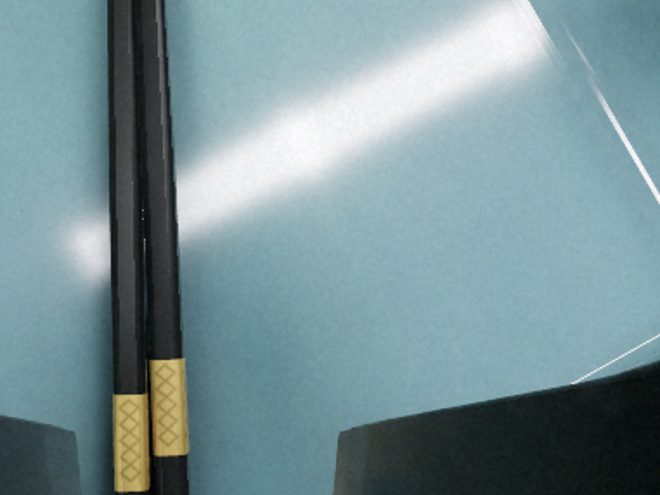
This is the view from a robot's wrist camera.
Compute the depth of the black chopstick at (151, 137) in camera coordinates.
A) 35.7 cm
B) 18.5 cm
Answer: B
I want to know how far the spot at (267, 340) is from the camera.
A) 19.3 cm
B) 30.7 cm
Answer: A
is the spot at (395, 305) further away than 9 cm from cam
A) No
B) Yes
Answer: B
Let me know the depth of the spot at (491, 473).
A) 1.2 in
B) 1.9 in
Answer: B
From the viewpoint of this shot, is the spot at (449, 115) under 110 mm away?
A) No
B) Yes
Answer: A
